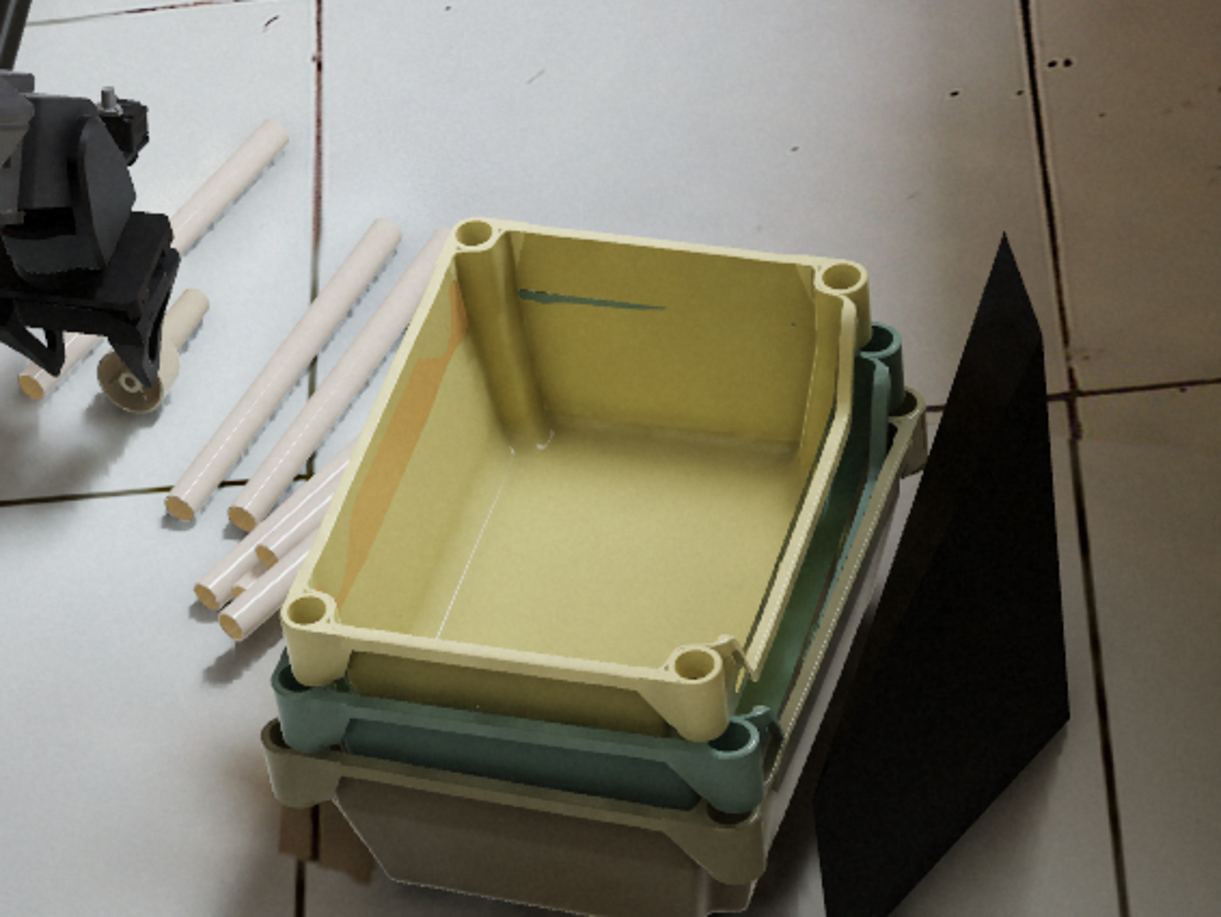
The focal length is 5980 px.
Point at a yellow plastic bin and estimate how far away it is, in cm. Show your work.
Location: (680, 529)
Edges: (356, 443), (821, 508)
Apparent size = sqrt((821 - 356)^2 + (508 - 443)^2) = 470 px
Actual size ≈ 23.3 cm
Distance from the camera = focal length * actual size / apparent size = 5980 * 23.3 / 470 = 296.5 cm
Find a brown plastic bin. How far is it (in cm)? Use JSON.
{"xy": [527, 836], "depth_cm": 292.5}
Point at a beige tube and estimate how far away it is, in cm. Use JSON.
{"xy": [400, 294], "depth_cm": 331.4}
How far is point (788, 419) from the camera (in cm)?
308.2
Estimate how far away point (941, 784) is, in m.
2.956
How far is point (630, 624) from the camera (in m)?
3.019
